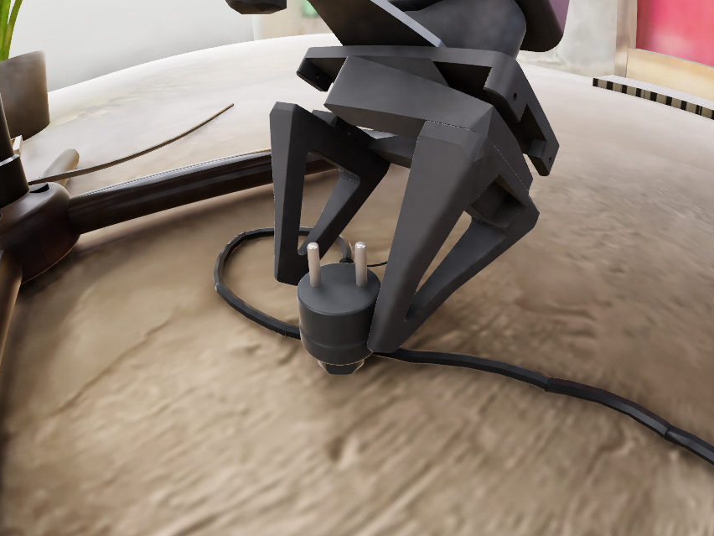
Query: Which one's nearer, the surface at (596, 330) or the surface at (677, 476)?
(1) the surface at (596, 330)
(2) the surface at (677, 476)
Result: 2
Query: Estimate depth: the power cord seen at (690, 442).
(1) 15.4 cm
(2) 6.6 cm
(3) 10.1 cm
(4) 4.3 cm
Result: 3
Query: Checking: how far is the black power plug seen at (339, 319) from my camera right now?
(1) 23.8 cm
(2) 7.2 cm
(3) 43.3 cm
(4) 13.1 cm
Result: 4
Query: In this image, is the surface at (147, 108) over 200 cm away from the camera?
(1) No
(2) Yes
Result: 1
